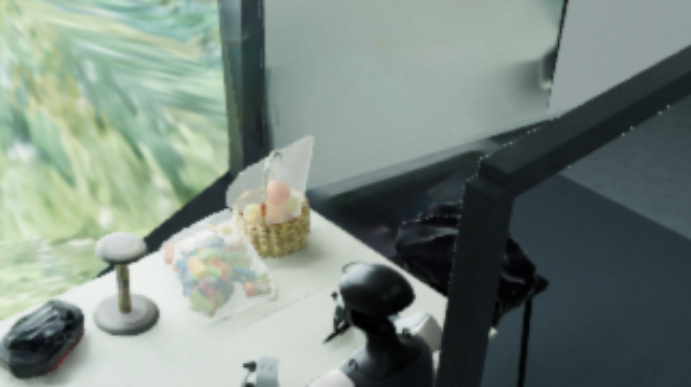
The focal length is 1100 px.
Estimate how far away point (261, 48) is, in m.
4.117
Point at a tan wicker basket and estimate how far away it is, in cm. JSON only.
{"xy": [255, 233], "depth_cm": 296.6}
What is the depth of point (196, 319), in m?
2.795
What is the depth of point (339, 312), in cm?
265.1
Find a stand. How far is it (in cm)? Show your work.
Position in the image: (108, 317)
Opposite edges: (125, 234), (125, 337)
Size in pixels = 337 - 234 = 103 px
True size ~ 25.9 cm
Distance = focal length * true size / size in pixels = 1100 * 25.9 / 103 = 276.6 cm
